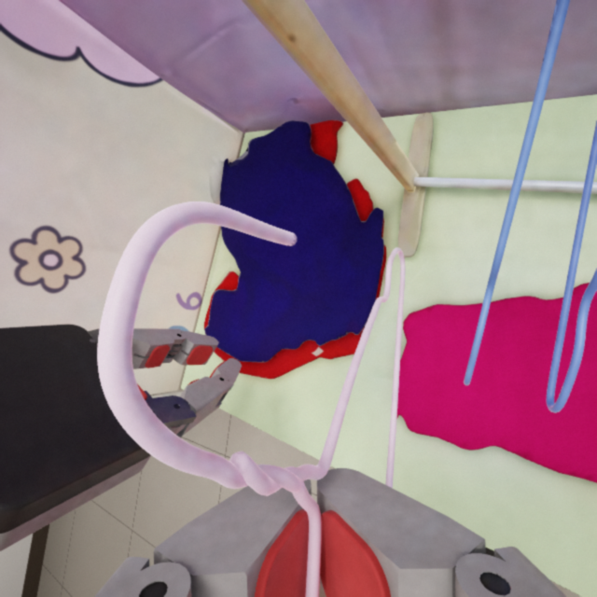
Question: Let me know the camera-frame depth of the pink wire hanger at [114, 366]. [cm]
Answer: About 4.1 centimetres.

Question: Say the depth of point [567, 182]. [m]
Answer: About 0.389 metres.

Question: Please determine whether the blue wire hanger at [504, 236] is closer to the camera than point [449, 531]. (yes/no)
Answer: No.

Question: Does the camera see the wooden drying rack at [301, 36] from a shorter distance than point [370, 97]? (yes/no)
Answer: Yes.

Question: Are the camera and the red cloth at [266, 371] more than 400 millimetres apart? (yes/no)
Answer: Yes.

